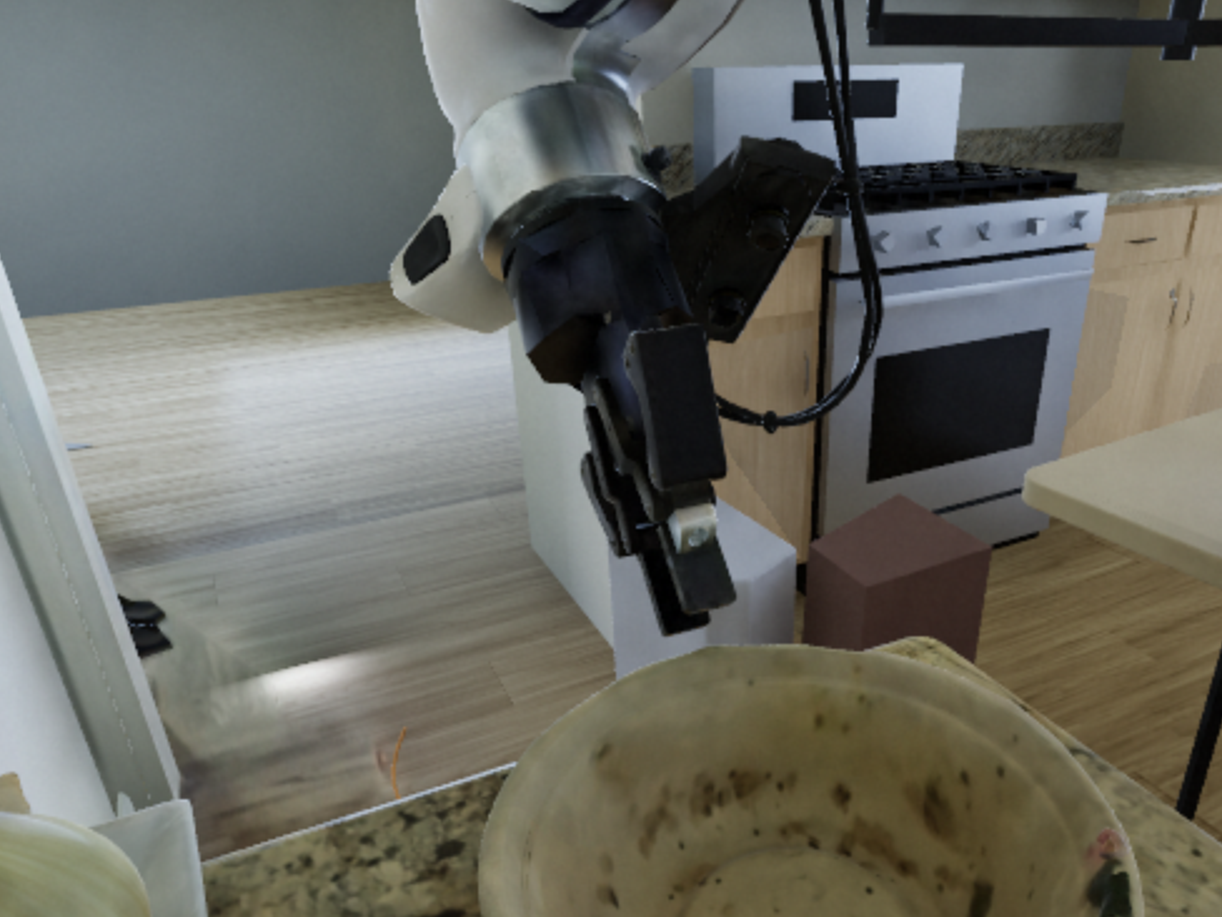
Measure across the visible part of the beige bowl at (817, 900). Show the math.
Real span ≈ 19.6 cm
Edge pixels: (478, 894), (1141, 894)
Span in pixels = 1141 - 478 = 663 px
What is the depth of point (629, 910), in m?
0.343
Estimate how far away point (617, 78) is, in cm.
41.5
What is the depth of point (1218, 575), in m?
0.567
